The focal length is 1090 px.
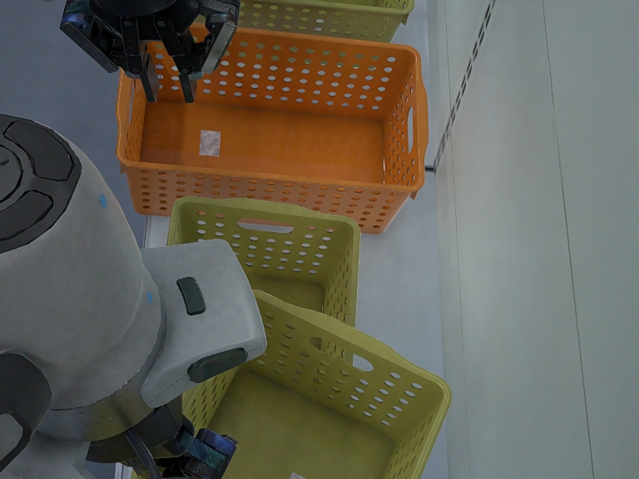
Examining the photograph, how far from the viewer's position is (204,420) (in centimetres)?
80.7

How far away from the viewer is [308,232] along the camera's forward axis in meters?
0.981

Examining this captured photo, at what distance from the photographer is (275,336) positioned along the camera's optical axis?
0.798 m

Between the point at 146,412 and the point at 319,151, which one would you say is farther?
the point at 319,151

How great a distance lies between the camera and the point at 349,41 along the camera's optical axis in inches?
41.56

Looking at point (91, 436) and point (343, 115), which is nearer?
point (91, 436)

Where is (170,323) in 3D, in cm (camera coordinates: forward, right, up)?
(52.7, -7.2, -4.1)

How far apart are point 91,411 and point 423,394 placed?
32.9 centimetres

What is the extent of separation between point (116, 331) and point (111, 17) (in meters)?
0.409

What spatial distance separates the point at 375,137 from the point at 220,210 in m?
0.249

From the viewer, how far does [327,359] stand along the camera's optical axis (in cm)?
79.3

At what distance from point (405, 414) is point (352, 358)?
0.106 metres

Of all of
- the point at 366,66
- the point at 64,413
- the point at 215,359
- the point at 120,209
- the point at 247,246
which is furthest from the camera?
the point at 366,66

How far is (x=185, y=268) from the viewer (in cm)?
54.7

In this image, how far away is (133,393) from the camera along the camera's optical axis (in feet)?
1.674

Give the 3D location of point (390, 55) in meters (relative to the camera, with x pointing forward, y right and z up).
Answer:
(1.069, 0.070, 0.180)

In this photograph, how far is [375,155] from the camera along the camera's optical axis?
113.5cm
